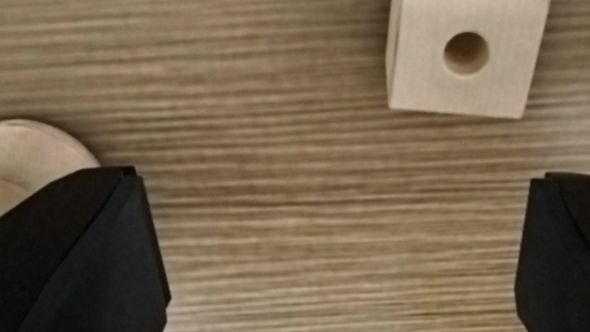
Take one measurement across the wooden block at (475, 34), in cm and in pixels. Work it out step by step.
Actual size ≈ 3.3 cm
Opposite edges: (388, 27), (541, 40)
Size in the image = √((541 − 388)² + (40 − 27)²) = 154 px
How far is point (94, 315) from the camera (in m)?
0.064
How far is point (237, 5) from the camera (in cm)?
15.8
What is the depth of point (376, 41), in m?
0.163
